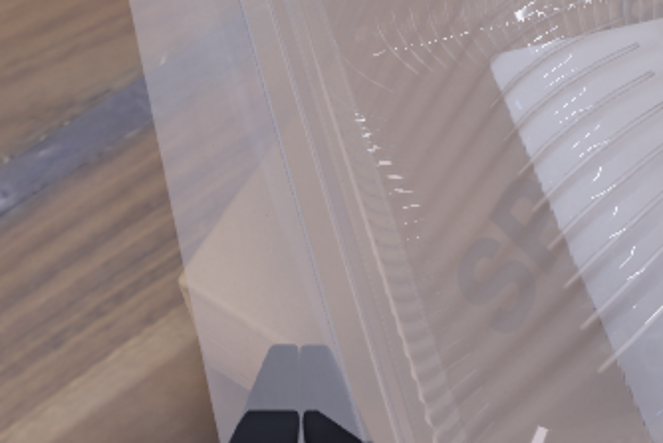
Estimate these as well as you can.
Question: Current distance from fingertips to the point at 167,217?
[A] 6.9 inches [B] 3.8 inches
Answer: [A]

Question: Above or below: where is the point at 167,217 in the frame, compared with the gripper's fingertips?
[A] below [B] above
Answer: [B]

